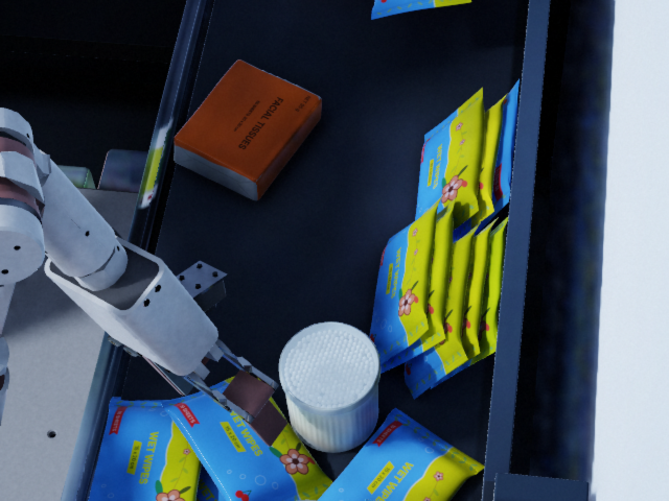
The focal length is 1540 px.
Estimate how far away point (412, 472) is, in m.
1.194
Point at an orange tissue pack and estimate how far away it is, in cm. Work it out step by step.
Location: (281, 115)
Endpoints: (209, 178), (284, 79)
Apparent span = √((284 - 209)² + (178 - 79)²) = 124 px
True span ≈ 11.5 cm
Distance = focal length × true span / apparent span = 1540 × 11.5 / 124 = 142.8 cm
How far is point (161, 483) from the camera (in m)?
1.186
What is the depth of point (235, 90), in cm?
138.0
